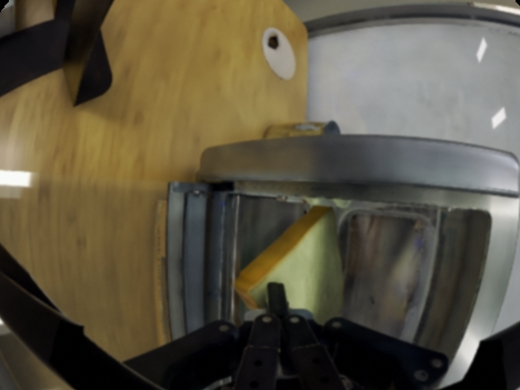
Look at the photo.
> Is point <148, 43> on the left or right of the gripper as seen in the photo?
left
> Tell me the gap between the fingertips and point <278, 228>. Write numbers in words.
seventy-four millimetres
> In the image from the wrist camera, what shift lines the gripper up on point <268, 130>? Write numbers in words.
left zero millimetres, then up one hundred thirty-five millimetres
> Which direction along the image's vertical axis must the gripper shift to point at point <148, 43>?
up
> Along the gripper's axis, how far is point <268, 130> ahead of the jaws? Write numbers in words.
one hundred sixty-four millimetres
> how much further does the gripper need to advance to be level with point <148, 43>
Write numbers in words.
thirty-five millimetres
